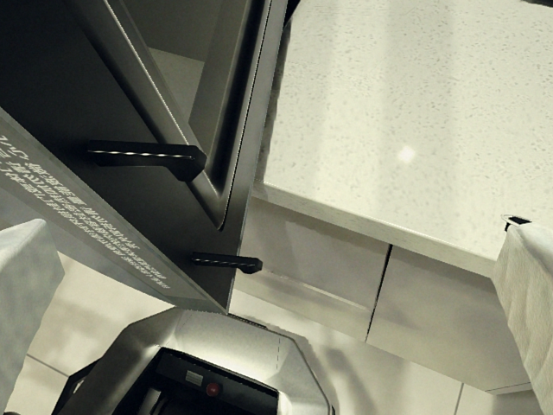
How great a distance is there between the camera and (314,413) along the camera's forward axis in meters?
0.782

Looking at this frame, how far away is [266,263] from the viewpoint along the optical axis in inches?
28.07

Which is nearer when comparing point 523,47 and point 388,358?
point 523,47

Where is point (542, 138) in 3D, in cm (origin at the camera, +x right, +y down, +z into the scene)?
(21.4, -5.5, 35.2)

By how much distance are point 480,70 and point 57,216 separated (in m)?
0.368

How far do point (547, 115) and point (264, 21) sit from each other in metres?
0.243

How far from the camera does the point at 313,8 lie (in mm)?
450

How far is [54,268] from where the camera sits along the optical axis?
9.0 centimetres

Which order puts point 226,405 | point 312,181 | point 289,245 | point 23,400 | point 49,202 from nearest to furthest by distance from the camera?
1. point 49,202
2. point 312,181
3. point 289,245
4. point 226,405
5. point 23,400

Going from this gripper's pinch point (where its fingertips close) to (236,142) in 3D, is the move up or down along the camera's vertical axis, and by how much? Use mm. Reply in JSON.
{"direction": "up", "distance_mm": 50}

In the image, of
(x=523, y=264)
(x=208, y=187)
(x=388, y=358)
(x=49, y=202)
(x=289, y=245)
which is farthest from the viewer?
(x=388, y=358)

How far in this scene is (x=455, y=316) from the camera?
543 millimetres

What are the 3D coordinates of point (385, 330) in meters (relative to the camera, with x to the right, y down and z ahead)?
(0.196, 0.221, 0.788)

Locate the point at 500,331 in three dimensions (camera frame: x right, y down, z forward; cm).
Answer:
(26.8, 14.8, 52.3)

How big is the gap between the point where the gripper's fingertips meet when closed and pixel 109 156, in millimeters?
73

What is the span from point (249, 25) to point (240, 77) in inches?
1.81

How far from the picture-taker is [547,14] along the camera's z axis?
0.405m

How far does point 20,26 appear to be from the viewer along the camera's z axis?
0.107m

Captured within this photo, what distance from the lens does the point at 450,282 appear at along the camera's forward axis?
451 mm

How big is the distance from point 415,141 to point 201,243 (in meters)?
0.215

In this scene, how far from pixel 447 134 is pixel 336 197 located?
108mm

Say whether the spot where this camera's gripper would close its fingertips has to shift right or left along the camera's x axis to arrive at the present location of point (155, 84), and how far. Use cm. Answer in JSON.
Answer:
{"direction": "left", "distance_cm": 5.5}

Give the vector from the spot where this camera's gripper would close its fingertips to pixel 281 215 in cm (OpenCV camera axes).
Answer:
(0.2, 0.2, 39.7)

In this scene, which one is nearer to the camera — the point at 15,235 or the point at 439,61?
the point at 15,235

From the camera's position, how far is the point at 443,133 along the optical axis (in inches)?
14.44

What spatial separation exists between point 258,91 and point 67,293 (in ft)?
3.687

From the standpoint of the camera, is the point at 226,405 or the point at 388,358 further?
the point at 388,358
